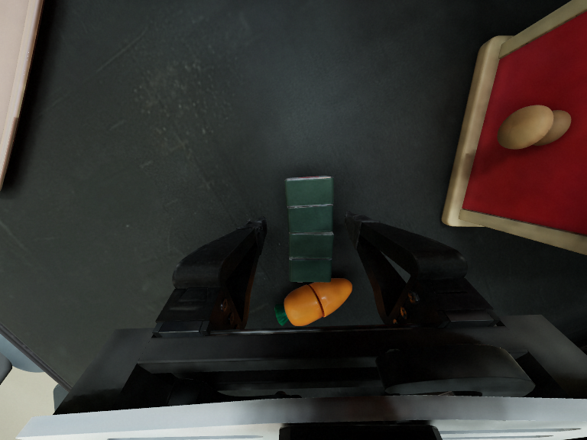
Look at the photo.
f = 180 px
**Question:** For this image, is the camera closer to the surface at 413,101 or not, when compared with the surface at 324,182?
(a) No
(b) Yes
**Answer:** a

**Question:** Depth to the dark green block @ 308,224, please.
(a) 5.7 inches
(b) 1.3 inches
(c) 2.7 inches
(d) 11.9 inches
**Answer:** a

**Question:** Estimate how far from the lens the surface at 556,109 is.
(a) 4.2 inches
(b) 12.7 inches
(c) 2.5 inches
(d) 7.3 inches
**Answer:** a

